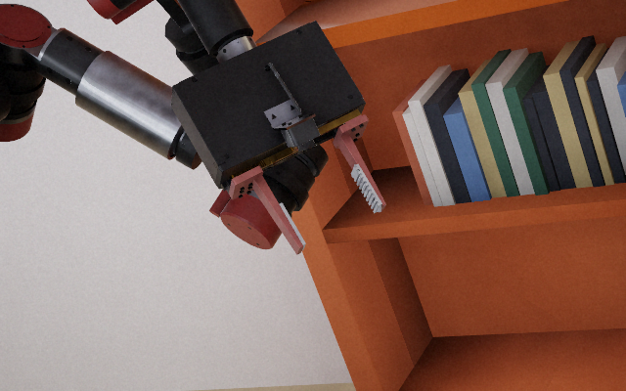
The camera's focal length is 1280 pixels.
Prompt: Is the distance from the camera to the spot at <69, 23> smaller than the distance from the camera to the spot at <519, 44>? Yes or no?
Response: No.

Prompt: Need to know the nearer one: the spot at <366, 67> or the spot at <322, 102>.
Response: spot at <322, 102>

Prompt: Is the spot at <310, 267> out past 14 ft from the camera? Yes or no?
Response: No.

